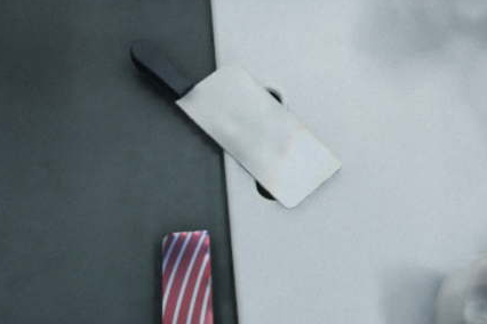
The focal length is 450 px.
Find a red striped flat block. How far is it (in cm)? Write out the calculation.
Pixel: (186, 277)
Opposite edges: (162, 307), (212, 307)
Size in pixels = 212 - 162 = 50 px
True size ≈ 2.5 cm
Depth = focal length × true size / size in pixels = 450 × 2.5 / 50 = 22.5 cm
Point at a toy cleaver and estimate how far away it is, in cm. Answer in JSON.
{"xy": [233, 103], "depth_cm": 27.9}
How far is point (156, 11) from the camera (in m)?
0.327
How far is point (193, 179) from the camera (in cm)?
26.8
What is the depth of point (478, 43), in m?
0.290
